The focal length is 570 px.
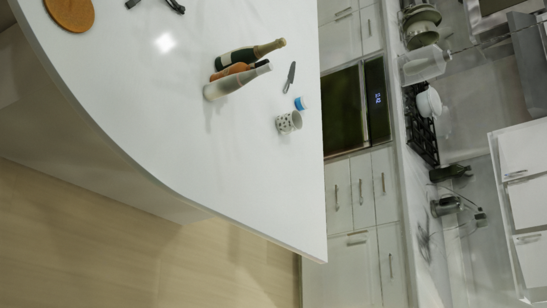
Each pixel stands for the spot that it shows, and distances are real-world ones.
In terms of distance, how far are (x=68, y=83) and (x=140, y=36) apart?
40.0cm

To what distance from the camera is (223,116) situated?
89.68 inches

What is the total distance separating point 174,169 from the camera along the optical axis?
77.29 inches

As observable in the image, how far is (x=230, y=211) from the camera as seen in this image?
2.159 m

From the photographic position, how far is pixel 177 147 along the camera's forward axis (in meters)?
2.008

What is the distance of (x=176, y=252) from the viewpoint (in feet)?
10.459

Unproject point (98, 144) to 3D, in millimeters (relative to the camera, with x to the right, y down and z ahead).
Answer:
(-722, -38, 2360)

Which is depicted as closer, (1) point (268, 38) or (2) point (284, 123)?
(2) point (284, 123)

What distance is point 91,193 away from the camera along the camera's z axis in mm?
2812

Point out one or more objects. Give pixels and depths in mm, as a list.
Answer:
- knife (291, 71): 2851 mm
- patterned white mug (287, 123): 2554 mm
- pale tall bottle (233, 81): 2130 mm

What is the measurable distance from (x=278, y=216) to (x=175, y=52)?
31.69 inches

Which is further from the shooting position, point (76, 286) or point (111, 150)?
point (76, 286)

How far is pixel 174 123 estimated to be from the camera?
2.028 m

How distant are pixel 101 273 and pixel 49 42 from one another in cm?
140.8

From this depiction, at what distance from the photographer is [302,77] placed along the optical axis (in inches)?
115.54

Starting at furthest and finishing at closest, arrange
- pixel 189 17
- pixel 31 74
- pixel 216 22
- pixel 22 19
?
pixel 216 22 → pixel 189 17 → pixel 31 74 → pixel 22 19

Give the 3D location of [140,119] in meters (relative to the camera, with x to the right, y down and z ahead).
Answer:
(-0.440, -0.114, 1.890)

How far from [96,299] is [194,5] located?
56.09 inches
